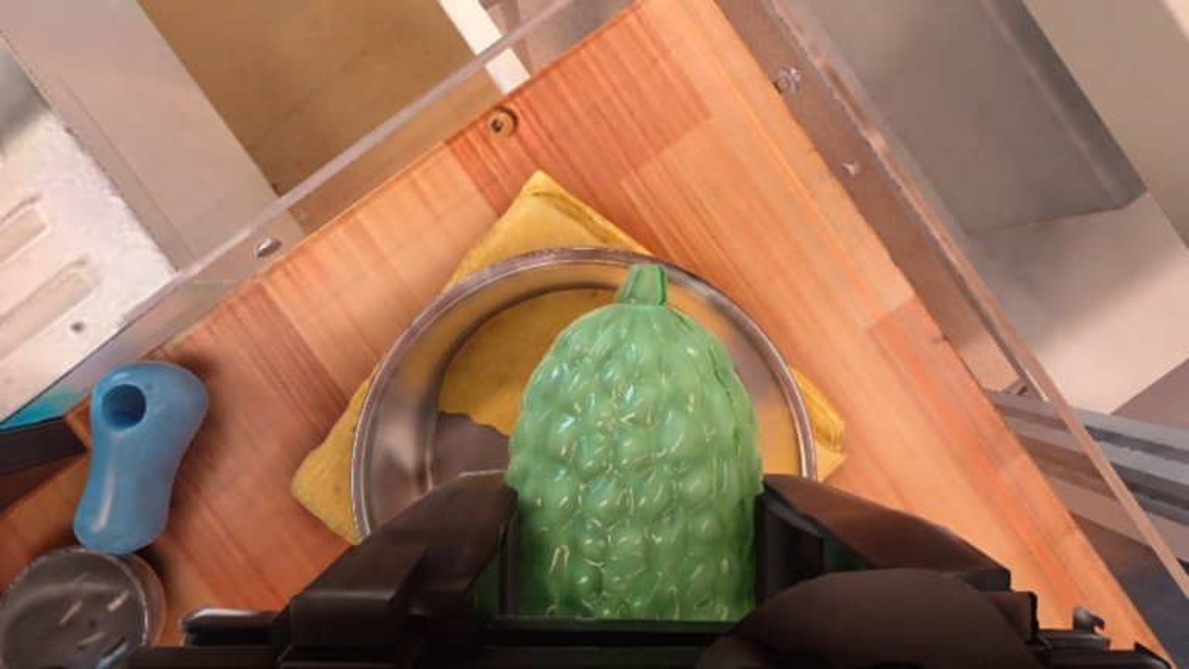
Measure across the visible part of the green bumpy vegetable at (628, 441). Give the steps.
Physical span ≈ 3.7 cm
Opposite edges: (509, 439), (758, 444)
Span in pixels = sqrt((758 - 509)^2 + (444 - 439)^2) = 249 px
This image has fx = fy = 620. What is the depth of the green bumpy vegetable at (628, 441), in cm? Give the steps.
Depth = focal length * physical span / span in pixels = 620 * 3.7 / 249 = 9.2 cm
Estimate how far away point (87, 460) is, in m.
0.16
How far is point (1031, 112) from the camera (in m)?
0.35
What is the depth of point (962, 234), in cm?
48.4
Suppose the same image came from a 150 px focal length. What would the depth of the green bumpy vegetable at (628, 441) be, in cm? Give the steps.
Depth = focal length * physical span / span in pixels = 150 * 3.7 / 249 = 2.2 cm
